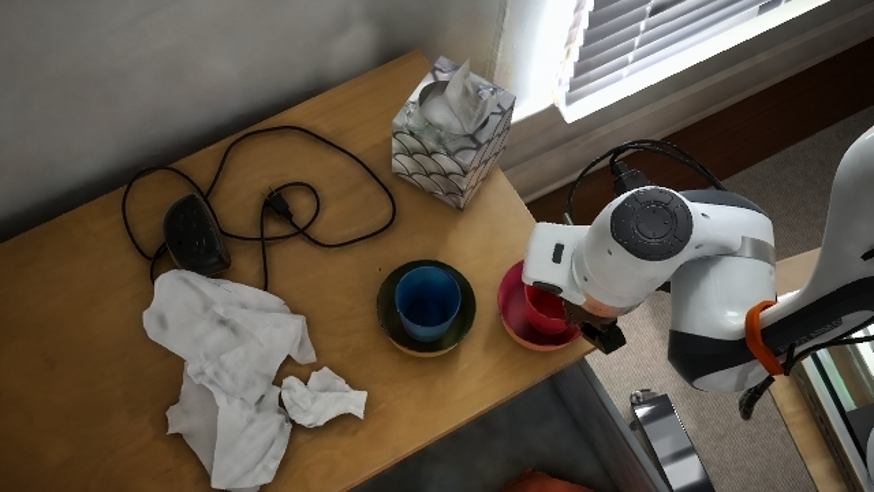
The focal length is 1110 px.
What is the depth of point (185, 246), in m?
1.361
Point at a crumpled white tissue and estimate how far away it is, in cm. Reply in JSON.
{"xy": [314, 410], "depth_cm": 130.8}
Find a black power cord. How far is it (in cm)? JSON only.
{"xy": [279, 209], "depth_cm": 141.1}
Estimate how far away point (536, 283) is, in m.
1.119
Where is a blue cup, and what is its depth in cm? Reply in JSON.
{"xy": [428, 289], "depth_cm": 136.2}
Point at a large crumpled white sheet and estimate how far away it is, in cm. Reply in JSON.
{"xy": [215, 387], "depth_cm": 128.0}
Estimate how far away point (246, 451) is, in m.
1.274
